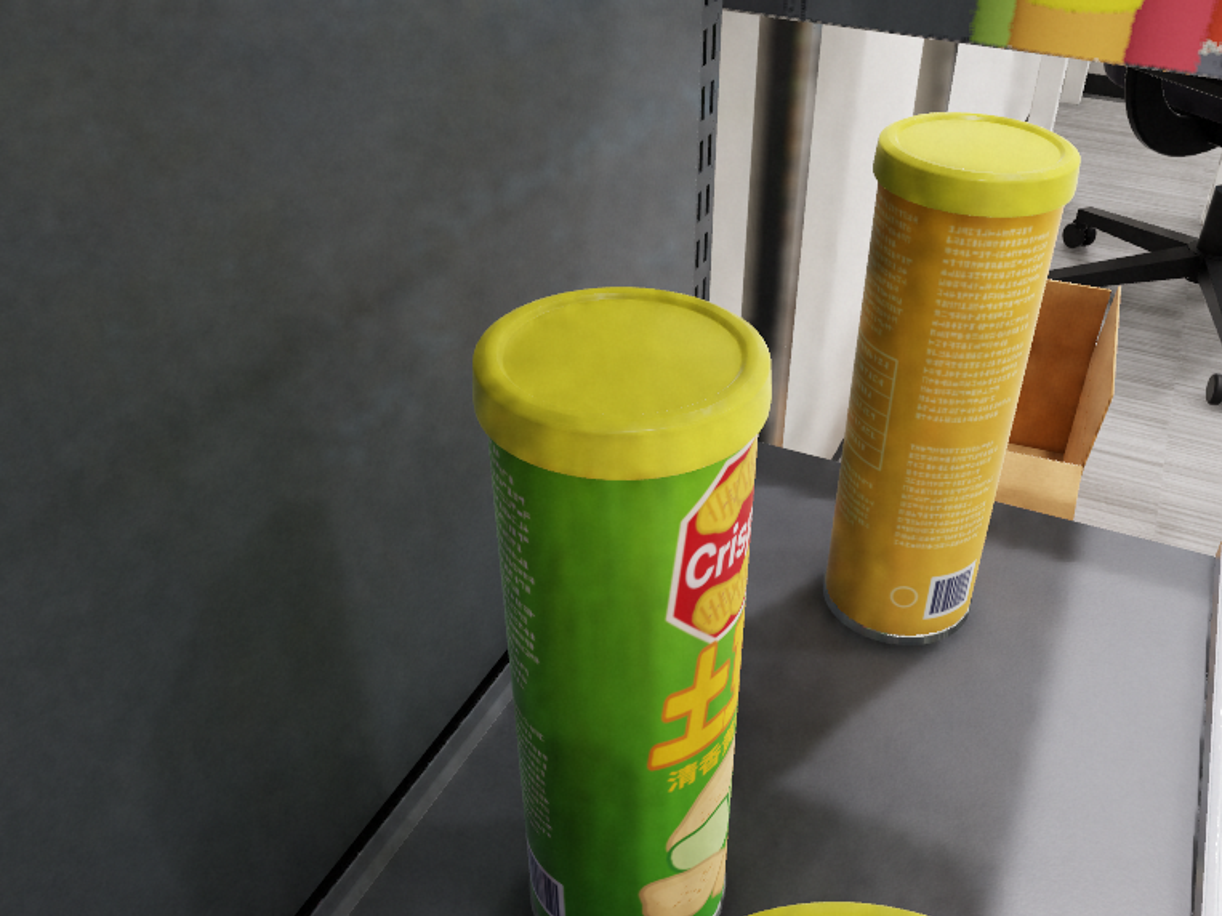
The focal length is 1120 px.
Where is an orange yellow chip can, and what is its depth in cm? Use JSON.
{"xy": [953, 282], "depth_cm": 39.4}
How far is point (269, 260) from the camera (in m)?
0.277
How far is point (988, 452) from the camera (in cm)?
44.3
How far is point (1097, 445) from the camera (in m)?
1.648
